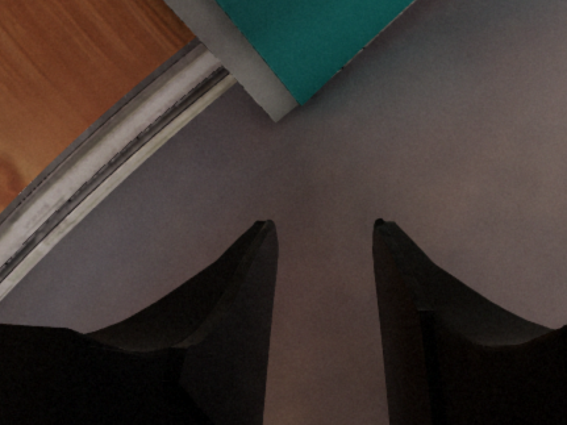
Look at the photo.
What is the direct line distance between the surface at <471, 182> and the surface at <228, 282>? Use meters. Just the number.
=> 0.145
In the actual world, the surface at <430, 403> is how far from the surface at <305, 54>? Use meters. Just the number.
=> 0.202
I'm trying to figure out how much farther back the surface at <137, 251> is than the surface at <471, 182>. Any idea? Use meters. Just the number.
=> 0.053
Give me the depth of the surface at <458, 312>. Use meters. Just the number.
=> 0.081
